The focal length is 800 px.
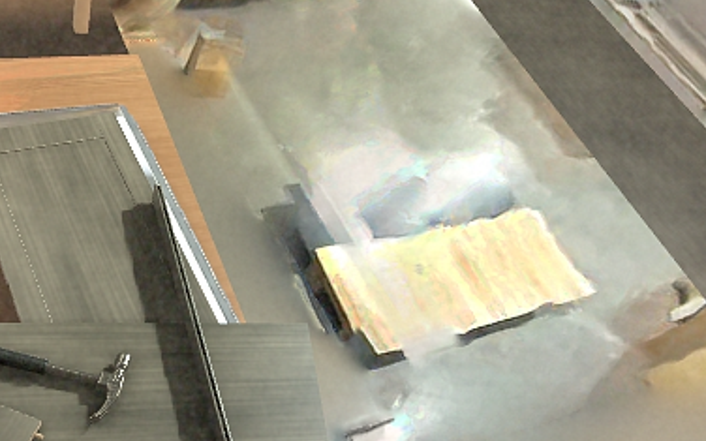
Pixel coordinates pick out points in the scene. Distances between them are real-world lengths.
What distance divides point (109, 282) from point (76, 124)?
37.6 cm

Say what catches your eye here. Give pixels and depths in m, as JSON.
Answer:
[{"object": "flat panel", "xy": [156, 370], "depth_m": 1.260}]

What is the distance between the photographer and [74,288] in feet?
4.33

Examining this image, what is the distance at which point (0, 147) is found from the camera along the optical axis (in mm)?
1460

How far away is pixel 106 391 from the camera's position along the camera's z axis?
1.20 metres

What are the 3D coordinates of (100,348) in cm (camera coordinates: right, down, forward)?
(-39.8, 20.0, 125.6)

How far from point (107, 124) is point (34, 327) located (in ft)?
1.59

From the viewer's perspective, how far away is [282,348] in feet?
4.44

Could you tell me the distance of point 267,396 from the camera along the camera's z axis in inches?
50.67

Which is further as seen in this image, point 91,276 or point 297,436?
point 91,276

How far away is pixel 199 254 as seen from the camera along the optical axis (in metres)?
1.51

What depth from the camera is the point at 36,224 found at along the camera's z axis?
138.0 centimetres

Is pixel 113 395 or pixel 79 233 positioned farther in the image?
pixel 79 233

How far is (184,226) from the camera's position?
1.54 m

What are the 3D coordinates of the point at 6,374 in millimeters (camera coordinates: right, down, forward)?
(-513, 227, 1185)

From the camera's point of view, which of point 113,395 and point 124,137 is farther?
point 124,137

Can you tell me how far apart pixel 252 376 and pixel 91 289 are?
1.001ft

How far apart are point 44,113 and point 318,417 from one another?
0.82 metres
